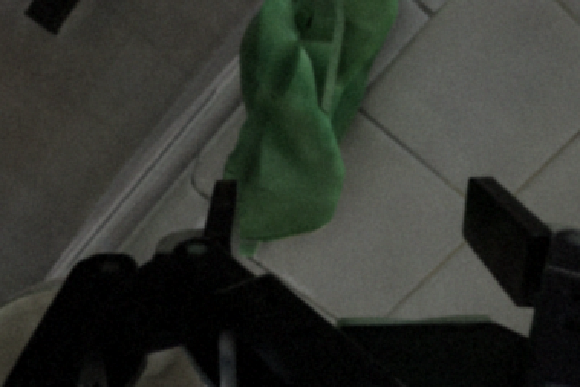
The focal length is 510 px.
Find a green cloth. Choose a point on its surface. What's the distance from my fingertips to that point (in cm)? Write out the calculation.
Where the fingertips would meet: pixel (349, 194), depth ≈ 17.2 cm
Green cloth: pixel (320, 91), depth ≈ 23.3 cm
Forward = object depth - fingertip depth = 23.3 - 17.2 = 6.1 cm
Right of the fingertips ≈ -0.4 cm
Down from the fingertips ≈ -4.0 cm
Distance = sqrt(forward^2 + right^2 + down^2) = sqrt(6.1^2 + (-0.4)^2 + (-4.0)^2) = 7.3 cm
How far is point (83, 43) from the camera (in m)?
1.17
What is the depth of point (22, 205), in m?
1.28
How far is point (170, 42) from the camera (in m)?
1.17
